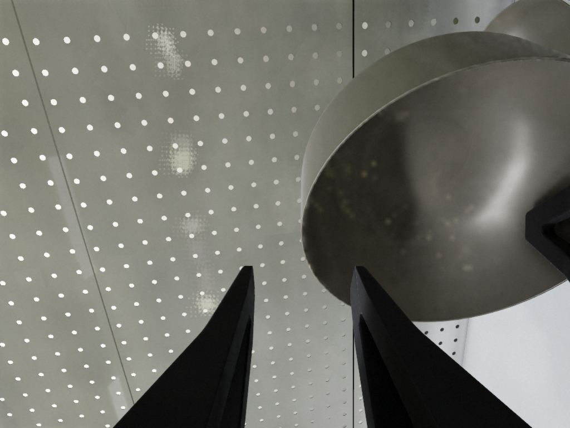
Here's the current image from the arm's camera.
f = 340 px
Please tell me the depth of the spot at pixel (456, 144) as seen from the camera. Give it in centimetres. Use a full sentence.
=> In this image, the depth of the spot at pixel (456, 144) is roughly 17.2 cm.
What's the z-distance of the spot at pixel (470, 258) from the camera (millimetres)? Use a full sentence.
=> Relative to the camera, the spot at pixel (470, 258) sits at a depth of 188 mm.
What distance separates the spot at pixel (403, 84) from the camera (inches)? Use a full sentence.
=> The z-distance from the camera to the spot at pixel (403, 84) is 4.1 in.
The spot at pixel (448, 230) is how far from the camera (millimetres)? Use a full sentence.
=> The spot at pixel (448, 230) sits 196 mm from the camera.
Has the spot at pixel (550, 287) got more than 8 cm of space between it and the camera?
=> Yes
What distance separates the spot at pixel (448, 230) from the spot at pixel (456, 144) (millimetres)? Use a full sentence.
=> As the crow flies, the spot at pixel (448, 230) to the spot at pixel (456, 144) is 52 mm.
